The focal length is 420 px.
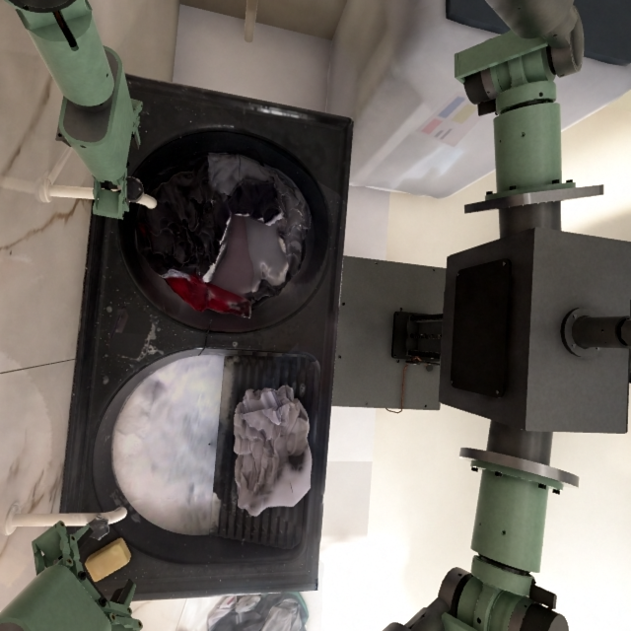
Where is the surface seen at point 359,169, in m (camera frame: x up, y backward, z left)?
(0.581, -1.656, -0.174)

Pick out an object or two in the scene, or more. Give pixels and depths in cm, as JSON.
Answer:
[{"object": "cloth", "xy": [246, 604], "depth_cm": 165.6}, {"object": "crumpled pale grey garment", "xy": [272, 480], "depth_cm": 90.7}, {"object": "red garment", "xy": [183, 284], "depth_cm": 98.2}, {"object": "crumpled dark purple garment", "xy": [248, 200], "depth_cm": 97.8}]

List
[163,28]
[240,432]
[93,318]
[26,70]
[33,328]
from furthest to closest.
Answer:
1. [163,28]
2. [240,432]
3. [93,318]
4. [33,328]
5. [26,70]

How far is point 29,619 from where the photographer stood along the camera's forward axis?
335mm

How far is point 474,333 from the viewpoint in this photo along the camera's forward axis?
2.177ft

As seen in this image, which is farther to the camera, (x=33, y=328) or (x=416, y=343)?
(x=416, y=343)

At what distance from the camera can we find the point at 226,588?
89.0 cm

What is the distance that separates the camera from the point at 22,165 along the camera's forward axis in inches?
21.66

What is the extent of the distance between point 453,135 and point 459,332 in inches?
35.55

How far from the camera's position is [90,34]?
0.301m

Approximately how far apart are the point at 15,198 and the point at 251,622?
69.24 inches

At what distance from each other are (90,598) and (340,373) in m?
1.087

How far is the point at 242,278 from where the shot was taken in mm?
1036

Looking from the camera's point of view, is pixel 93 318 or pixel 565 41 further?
pixel 93 318

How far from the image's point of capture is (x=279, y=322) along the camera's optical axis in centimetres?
95.7

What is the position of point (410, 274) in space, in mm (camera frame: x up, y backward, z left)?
(150, -1527, -348)

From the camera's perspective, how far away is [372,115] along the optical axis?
4.152 ft

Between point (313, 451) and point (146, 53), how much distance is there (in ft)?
3.977
